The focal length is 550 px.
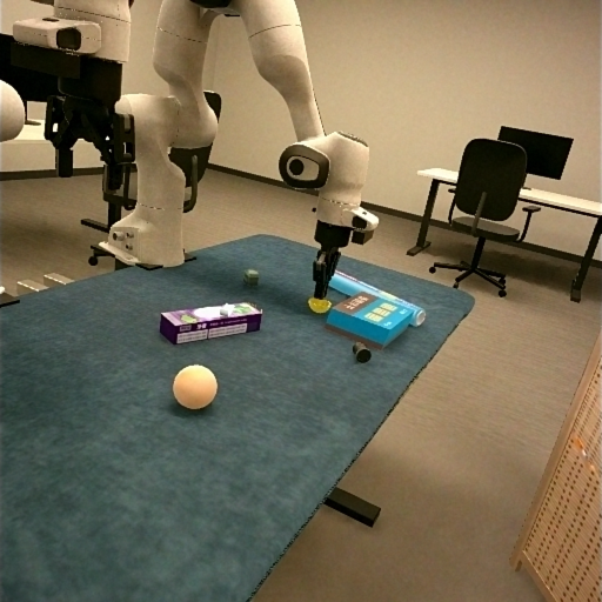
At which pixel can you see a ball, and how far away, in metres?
[198,389], 0.765 metres

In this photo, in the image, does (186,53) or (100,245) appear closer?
(186,53)

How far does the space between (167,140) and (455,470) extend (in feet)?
5.03

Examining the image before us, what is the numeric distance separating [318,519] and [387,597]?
12.22 inches

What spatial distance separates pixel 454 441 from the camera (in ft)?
7.25

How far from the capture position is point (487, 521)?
179.6 centimetres

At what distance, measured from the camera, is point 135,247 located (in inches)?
52.31

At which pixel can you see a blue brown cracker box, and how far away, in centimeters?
[348, 315], 111.4 centimeters

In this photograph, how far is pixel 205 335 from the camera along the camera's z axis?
1.01 m

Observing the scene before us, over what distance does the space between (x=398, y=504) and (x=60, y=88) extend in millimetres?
1580

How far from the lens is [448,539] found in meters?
1.69

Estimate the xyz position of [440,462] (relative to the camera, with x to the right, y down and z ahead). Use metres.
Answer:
(0.522, 0.606, 2.058)

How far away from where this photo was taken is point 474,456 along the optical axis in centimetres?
213.3

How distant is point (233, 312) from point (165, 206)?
39.6 cm

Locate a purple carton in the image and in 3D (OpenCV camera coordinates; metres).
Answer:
[171, 323], at (-0.229, 0.040, 0.968)

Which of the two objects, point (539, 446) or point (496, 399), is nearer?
point (539, 446)

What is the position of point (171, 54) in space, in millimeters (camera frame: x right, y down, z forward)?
(-274, -520, 1159)

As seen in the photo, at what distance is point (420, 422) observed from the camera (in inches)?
90.60

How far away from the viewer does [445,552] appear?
163.7 centimetres

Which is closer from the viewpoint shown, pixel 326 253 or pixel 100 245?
pixel 326 253
